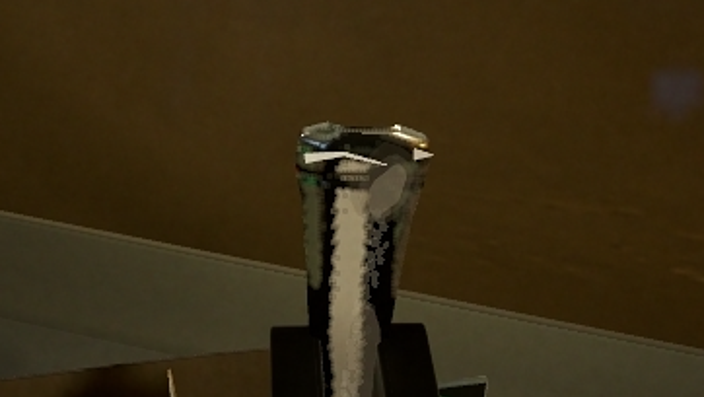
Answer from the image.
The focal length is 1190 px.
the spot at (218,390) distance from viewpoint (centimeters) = 30.0
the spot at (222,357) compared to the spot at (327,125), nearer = spot at (327,125)
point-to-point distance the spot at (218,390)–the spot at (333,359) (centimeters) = 14.1
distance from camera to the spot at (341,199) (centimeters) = 14.6
